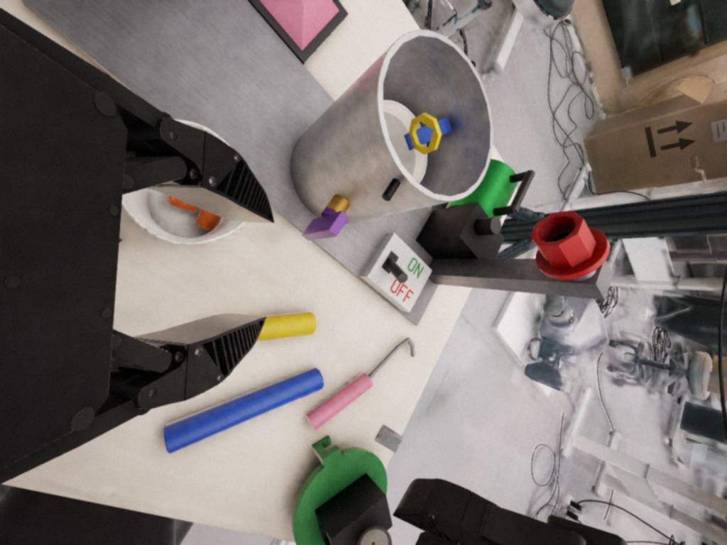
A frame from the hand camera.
1. What move in the plane normal to the approach direction makes the tool tip face the lid located at 356,509 head-on? No need to be exact.
Right by 4 cm and down by 23 cm.
2. What's the tool-frame vertical offset between the gripper's line and the yellow pipe located at 280,325? No need to be exact.
Down by 5 cm.
3. Where do I need to move, side to side and up and down, to be pointing at the surface at 334,91? No need to be exact.
Right by 1 cm and up by 20 cm.
